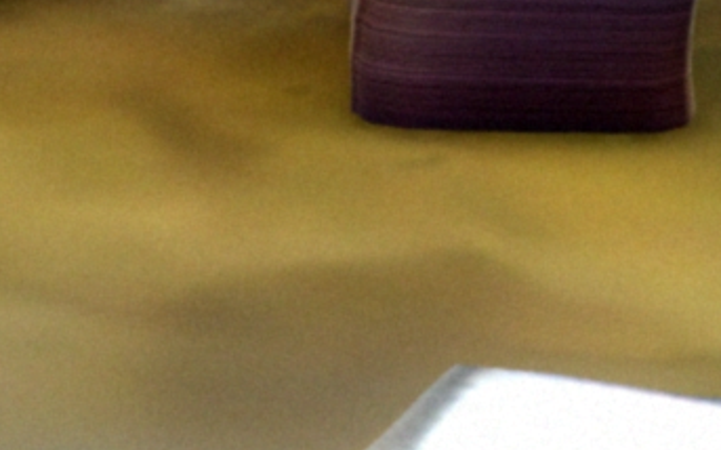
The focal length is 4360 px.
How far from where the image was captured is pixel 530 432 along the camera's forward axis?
1.595 m

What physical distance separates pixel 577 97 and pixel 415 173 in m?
0.093

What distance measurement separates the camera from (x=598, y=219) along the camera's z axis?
1829mm

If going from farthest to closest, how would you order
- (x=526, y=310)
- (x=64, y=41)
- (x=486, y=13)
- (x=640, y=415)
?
1. (x=64, y=41)
2. (x=486, y=13)
3. (x=526, y=310)
4. (x=640, y=415)

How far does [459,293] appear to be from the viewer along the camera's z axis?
5.701 feet

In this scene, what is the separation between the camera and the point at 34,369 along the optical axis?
5.387 ft

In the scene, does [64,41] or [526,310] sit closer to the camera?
[526,310]

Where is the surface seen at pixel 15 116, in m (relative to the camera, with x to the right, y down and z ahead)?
(-0.153, -0.048, 1.933)

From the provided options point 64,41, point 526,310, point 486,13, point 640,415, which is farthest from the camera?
point 64,41

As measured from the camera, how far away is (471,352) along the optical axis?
167.6 centimetres

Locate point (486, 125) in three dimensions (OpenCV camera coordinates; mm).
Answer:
(56, -44, 1934)

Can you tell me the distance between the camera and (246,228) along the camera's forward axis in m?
1.803

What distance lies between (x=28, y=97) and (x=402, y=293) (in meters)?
0.292

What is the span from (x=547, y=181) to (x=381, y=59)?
0.324 ft

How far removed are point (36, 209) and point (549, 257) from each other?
216 mm

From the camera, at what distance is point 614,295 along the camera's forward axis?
68.59 inches

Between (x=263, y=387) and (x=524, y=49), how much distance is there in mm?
328

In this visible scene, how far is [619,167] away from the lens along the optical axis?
189.7 centimetres

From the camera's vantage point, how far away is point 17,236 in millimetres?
1783

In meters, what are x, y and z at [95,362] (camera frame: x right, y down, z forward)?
(-0.100, 0.052, 1.650)

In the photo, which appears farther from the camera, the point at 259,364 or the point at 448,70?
the point at 448,70

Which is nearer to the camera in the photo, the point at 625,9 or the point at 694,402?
the point at 694,402

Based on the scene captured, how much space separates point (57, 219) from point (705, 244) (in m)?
0.268
